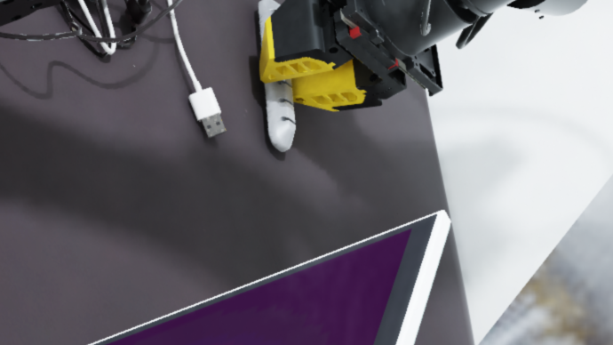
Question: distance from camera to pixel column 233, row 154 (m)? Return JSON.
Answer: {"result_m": 1.64}

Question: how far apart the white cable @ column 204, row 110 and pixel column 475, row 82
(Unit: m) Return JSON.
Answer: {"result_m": 0.36}

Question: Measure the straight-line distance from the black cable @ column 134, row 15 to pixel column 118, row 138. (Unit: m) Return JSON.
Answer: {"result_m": 0.09}

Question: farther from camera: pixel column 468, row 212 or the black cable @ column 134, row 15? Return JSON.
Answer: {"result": "pixel column 468, row 212"}

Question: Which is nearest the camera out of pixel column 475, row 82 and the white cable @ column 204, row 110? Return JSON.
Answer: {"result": "white cable @ column 204, row 110"}

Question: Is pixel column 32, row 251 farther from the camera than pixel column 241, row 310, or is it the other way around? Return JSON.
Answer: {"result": "pixel column 32, row 251"}

